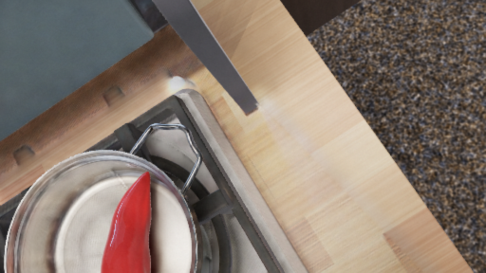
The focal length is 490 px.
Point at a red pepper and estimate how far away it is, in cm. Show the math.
Location: (135, 202)
Endpoints: (111, 222), (150, 222)
Size in pixels = 150 − 111 = 39 px
Physical size ≈ 1.9 cm
Depth = focal length × physical size ÷ size in pixels = 490 × 1.9 ÷ 39 = 23.9 cm
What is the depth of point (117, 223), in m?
0.244
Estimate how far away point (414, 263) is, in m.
0.262
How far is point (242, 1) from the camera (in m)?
0.310
